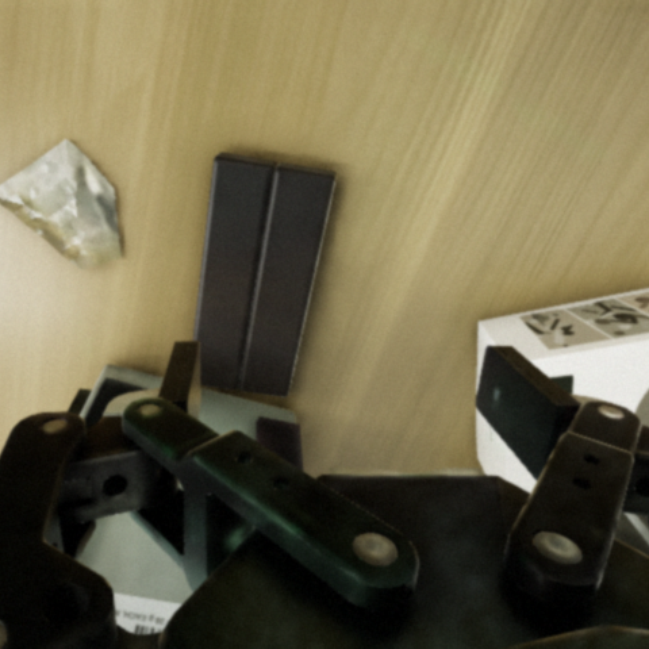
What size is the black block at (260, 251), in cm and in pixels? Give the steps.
True size: about 14.4 cm
Edges: (238, 389), (276, 161)
Apparent size = sqrt((276 - 238)^2 + (389 - 161)^2) = 231 px
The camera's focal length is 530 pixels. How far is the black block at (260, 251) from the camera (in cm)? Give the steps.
Depth = focal length * true size / apparent size = 530 * 14.4 / 231 = 33.0 cm
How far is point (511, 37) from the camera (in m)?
0.270
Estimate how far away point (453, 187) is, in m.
0.304
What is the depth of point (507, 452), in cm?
31.3
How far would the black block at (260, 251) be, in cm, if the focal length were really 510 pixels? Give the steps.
Depth = focal length * true size / apparent size = 510 * 14.4 / 231 = 31.8 cm
